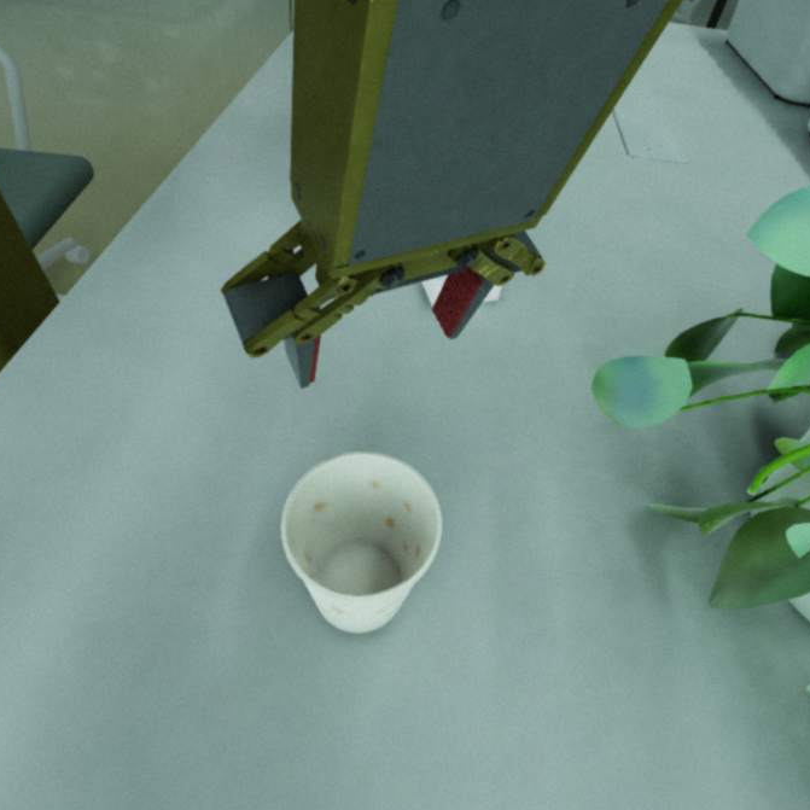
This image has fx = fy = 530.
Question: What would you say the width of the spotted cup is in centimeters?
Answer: 7.4 cm

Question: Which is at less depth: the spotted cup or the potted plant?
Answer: the potted plant

